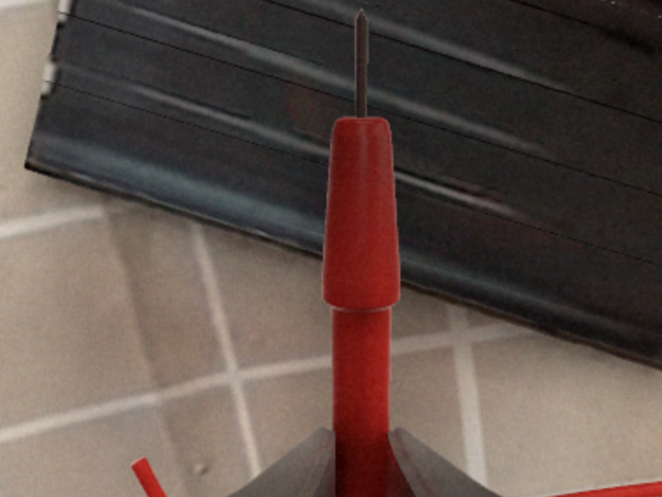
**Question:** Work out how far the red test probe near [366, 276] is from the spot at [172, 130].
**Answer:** approximately 0.057 metres

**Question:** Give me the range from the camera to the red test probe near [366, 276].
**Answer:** approximately 0.088 metres

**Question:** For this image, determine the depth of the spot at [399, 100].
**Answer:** approximately 0.127 metres

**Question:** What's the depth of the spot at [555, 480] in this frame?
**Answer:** approximately 0.147 metres

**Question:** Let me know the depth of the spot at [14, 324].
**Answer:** approximately 0.139 metres

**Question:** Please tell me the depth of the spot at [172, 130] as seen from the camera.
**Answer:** approximately 0.129 metres

